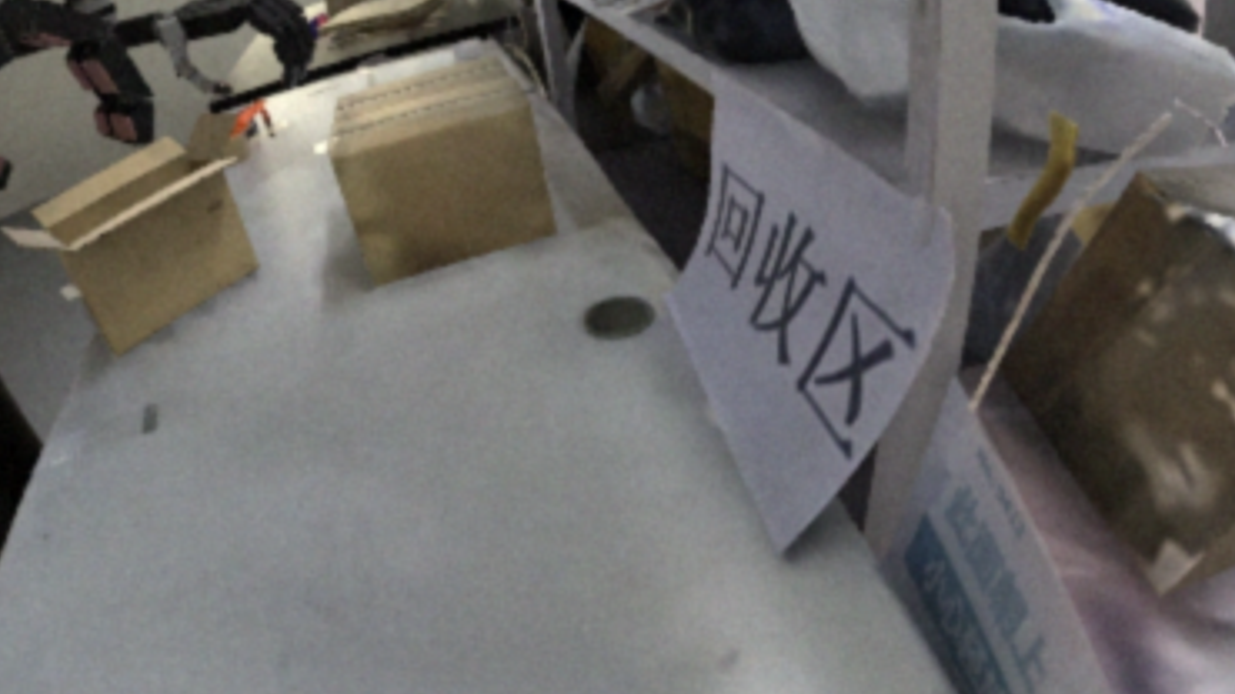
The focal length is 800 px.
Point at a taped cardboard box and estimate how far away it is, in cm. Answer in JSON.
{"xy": [458, 201], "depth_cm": 72.9}
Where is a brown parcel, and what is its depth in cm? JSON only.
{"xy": [1206, 275], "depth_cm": 23.8}
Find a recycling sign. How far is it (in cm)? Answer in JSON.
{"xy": [819, 341], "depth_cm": 44.8}
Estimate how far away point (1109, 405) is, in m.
0.289
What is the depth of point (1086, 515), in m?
0.297
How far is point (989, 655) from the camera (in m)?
0.332
